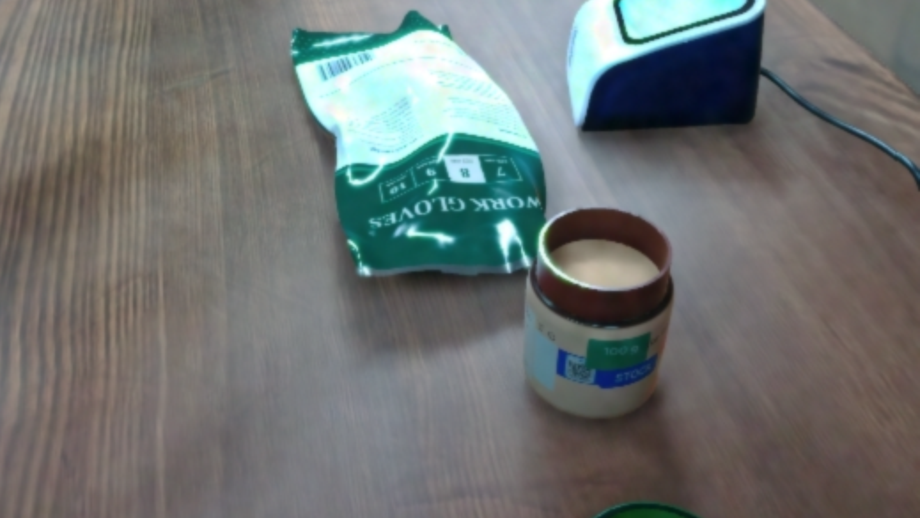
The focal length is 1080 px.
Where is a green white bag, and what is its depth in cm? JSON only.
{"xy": [463, 156], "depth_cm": 62.3}
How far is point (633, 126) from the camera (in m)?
0.690
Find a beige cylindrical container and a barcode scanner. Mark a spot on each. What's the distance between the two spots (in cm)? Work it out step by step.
Beige cylindrical container: pixel (610, 256), depth ≈ 50.8 cm
Barcode scanner: pixel (653, 25), depth ≈ 71.3 cm
Difference in the image plane ≈ 16.0 cm
Depth difference = 71.3 − 50.8 = 20.5 cm
Straight-line distance = √(difference in the image plane² + depth difference²) = √(16.0² + 20.5²) = 26.0 cm
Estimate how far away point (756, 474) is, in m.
0.484
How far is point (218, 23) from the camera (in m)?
0.843
